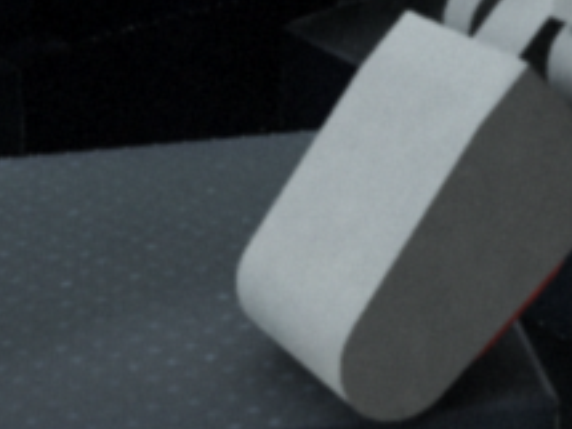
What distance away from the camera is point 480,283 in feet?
0.770

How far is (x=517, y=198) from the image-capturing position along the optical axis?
0.764 feet

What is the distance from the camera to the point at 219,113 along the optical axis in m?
0.572

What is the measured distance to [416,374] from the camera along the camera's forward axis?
0.235 meters

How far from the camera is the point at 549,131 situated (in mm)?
232

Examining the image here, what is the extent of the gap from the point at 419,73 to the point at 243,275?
0.132 feet

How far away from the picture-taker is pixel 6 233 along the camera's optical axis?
31.5 cm

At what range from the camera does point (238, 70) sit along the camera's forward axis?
0.569 metres

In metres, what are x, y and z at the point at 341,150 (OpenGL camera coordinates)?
(0.008, 0.009, -0.249)

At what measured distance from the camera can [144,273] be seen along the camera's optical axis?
293mm

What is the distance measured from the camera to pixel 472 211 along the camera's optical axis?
0.230m

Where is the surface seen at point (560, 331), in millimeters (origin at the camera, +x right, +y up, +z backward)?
(79, -34, -490)

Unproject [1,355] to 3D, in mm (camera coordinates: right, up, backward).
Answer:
(-43, -21, -267)
